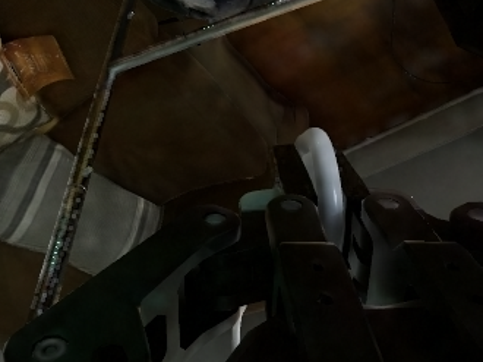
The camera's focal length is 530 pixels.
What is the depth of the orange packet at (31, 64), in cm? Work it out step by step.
Real size ≈ 11.8 cm
Endpoints: (16, 73), (61, 50)
Size in the image = sqrt((61 - 16)^2 + (73 - 50)^2) = 51 px
Distance from the camera = focal length * real size / size in the image = 530 * 11.8 / 51 = 122.6 cm
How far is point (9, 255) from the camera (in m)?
1.525
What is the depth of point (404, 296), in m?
0.100
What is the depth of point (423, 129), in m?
1.898
